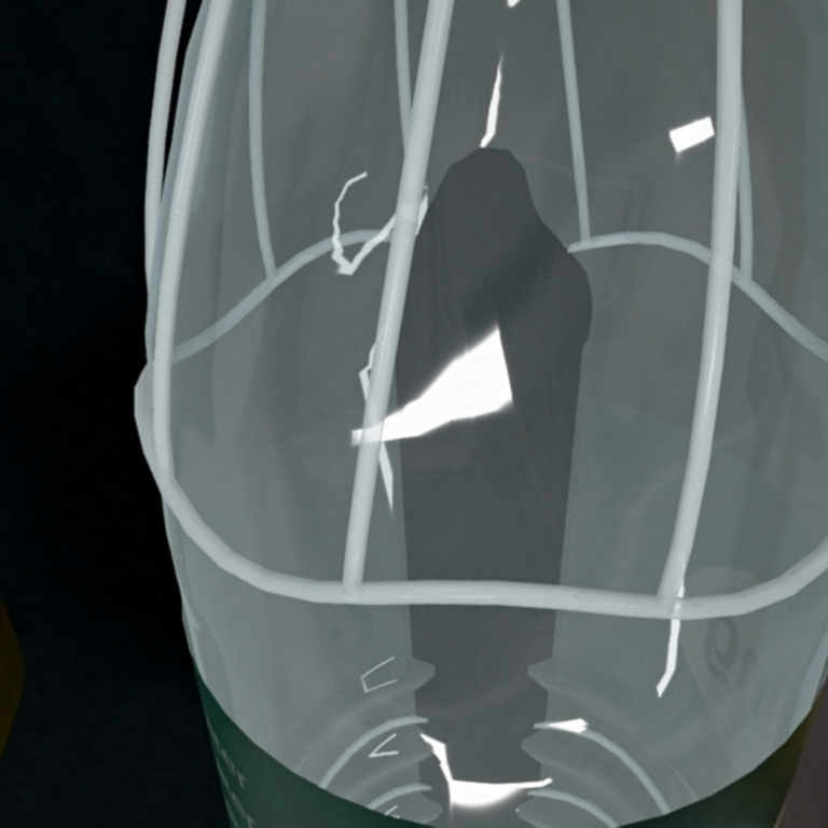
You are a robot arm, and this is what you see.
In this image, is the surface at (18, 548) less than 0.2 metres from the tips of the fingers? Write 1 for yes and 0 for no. 1
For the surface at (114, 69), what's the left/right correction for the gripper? It comes to 0.033 metres left.
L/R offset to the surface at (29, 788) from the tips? 0.071 metres left, more or less.
